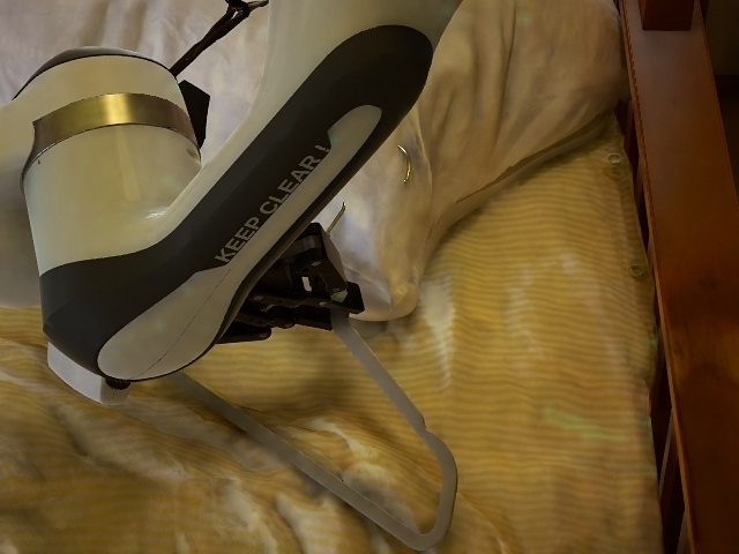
Prompt: Distance, the grey coat hanger seen at column 410, row 413 to the surface at column 419, row 546? (Unit: feet)
Response: around 0.3 feet

Prompt: What's the depth of the surface at column 419, row 546 in this frame? (Unit: feet)
Response: around 3.3 feet

Prompt: Measure the surface at column 681, row 122 to the surface at column 268, row 315, straight line. (Unit: feet)
Response: around 1.2 feet

